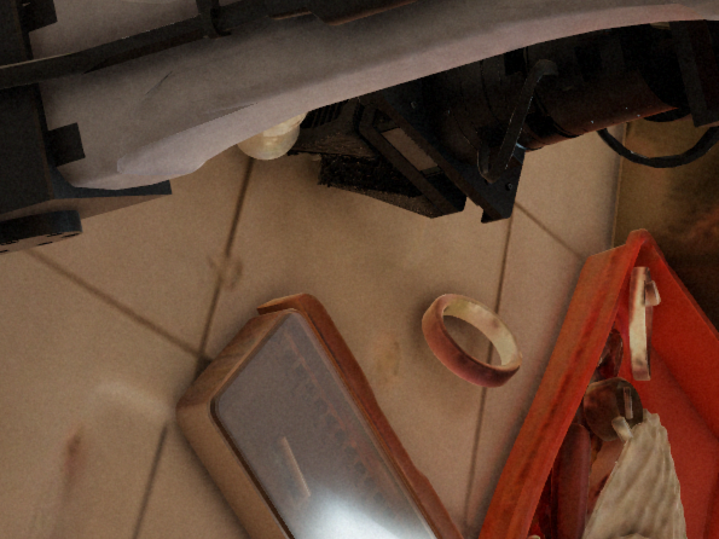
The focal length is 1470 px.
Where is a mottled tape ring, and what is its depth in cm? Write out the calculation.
Location: (435, 342)
Opposite edges: (433, 302), (510, 379)
Apparent size = √((510 - 433)² + (379 - 302)²) = 109 px
Actual size ≈ 5.7 cm
Distance from the camera = focal length × actual size / apparent size = 1470 × 5.7 / 109 = 76.9 cm
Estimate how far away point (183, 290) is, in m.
0.672
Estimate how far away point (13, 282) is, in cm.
60.6
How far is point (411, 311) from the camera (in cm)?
78.7
